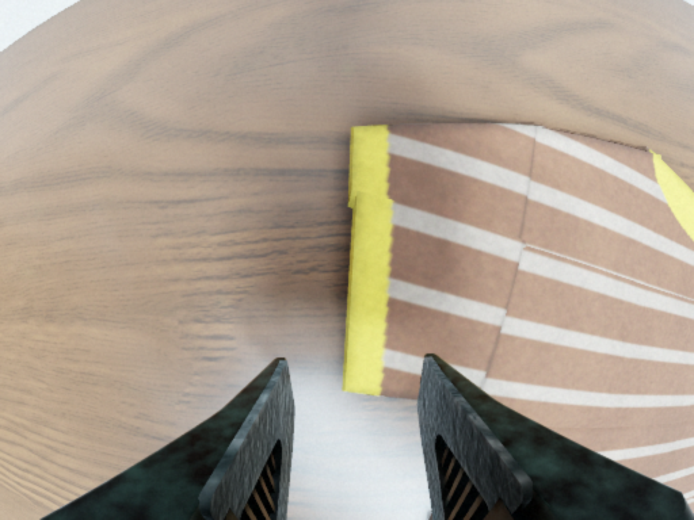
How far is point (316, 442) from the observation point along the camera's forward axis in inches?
5.14

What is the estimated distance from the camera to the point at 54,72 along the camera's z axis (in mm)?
131

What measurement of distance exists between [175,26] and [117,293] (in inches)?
5.24

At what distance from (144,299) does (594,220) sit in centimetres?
19.9

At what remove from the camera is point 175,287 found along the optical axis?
0.131 metres

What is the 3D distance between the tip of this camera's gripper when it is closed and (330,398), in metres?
0.043

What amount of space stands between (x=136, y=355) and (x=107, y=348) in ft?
0.058

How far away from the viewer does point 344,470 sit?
0.428ft

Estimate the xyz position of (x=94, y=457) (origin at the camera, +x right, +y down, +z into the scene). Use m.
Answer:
(-0.140, 0.109, 0.132)

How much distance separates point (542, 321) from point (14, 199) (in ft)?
0.920

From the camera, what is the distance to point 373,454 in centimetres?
13.0

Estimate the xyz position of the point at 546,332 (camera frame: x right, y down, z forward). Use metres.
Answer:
(0.083, 0.030, 0.124)

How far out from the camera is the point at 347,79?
12.9cm

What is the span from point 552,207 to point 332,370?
0.111 meters

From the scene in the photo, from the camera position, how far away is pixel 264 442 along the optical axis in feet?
0.198

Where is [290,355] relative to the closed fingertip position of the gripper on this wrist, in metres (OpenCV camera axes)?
(-0.024, 0.005, 0.035)

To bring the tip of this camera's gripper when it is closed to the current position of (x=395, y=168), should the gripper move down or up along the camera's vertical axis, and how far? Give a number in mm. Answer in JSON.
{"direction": "up", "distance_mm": 67}

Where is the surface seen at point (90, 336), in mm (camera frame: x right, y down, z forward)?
(-124, 37, 132)

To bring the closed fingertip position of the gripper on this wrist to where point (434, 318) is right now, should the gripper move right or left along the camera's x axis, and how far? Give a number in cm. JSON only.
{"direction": "right", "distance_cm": 3.0}

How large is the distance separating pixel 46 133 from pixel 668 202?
33.8cm

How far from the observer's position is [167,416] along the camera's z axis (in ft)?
0.431

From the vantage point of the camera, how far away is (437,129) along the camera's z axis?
12.4 centimetres
